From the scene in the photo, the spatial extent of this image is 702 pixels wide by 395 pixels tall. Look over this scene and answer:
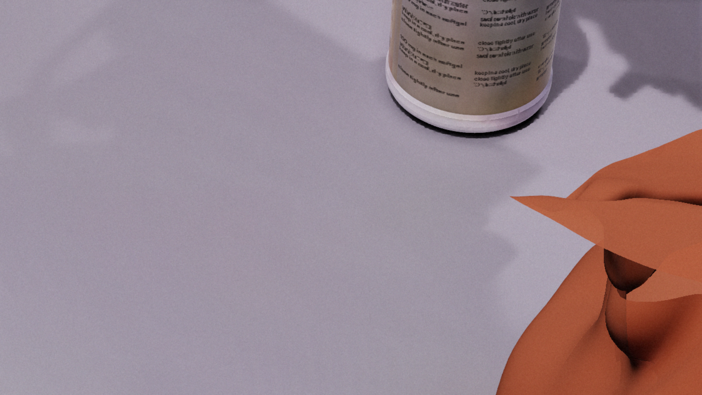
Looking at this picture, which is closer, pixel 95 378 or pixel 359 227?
pixel 95 378

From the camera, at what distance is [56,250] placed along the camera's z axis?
53.1 centimetres

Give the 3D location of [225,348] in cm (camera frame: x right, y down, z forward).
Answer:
(-3.6, 4.3, 50.5)

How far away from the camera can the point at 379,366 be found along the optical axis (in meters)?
0.502

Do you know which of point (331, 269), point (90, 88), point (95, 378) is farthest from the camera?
point (90, 88)

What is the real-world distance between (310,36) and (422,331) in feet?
0.464

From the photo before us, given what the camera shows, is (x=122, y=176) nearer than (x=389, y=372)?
No

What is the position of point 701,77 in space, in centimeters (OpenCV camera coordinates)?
(12.0, -4.1, 60.3)

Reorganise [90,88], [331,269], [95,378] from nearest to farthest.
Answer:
[95,378]
[331,269]
[90,88]

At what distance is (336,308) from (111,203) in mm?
82

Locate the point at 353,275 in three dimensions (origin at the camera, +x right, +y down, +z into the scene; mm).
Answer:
(1, 23, 528)

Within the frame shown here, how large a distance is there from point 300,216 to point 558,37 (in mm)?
129

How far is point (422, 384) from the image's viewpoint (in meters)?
0.498

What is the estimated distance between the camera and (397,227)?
0.544m

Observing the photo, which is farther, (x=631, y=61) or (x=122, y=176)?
(x=631, y=61)

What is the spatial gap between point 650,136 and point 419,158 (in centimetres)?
7.8

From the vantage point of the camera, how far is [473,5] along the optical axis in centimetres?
53.9

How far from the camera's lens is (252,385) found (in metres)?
0.495

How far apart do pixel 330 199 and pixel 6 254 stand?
0.101 m

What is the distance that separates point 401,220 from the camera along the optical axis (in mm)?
546

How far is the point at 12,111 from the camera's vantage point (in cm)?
57.7

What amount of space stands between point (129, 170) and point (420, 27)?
103mm

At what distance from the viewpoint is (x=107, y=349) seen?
50.3 centimetres
